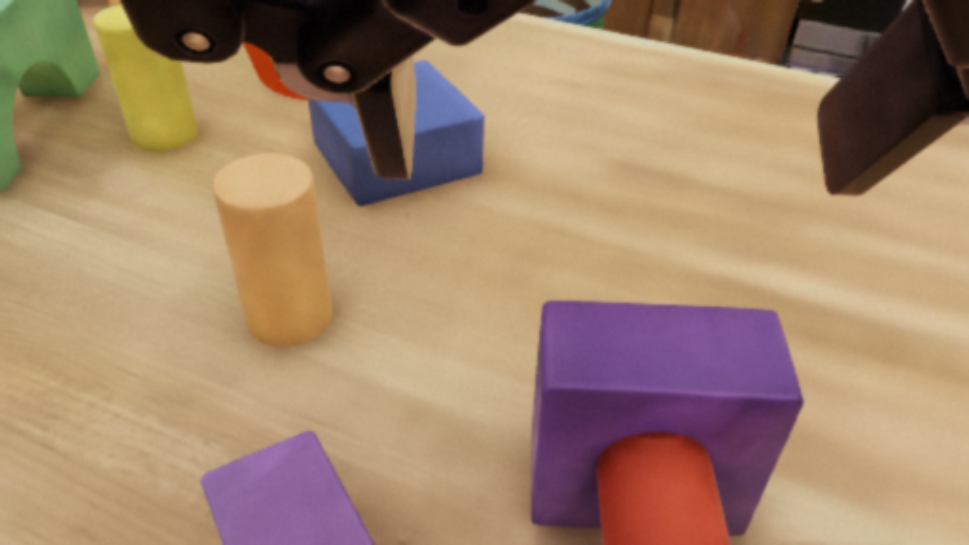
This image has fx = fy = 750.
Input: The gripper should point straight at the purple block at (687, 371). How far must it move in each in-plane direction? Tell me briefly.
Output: Just 34 millimeters to the right and 33 millimeters down.
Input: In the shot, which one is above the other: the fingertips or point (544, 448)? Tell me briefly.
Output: The fingertips appear above point (544, 448) in the shot.
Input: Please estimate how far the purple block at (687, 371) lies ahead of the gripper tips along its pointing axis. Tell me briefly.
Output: 64 millimeters.
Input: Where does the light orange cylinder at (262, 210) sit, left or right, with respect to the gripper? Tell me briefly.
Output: Looks like left.
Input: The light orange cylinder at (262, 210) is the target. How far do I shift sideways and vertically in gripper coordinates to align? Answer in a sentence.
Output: The sideways and vertical offset from the gripper's axis to the light orange cylinder at (262, 210) is 107 millimeters to the left and 33 millimeters up.
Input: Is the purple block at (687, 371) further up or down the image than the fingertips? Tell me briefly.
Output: The purple block at (687, 371) is further down in the image.
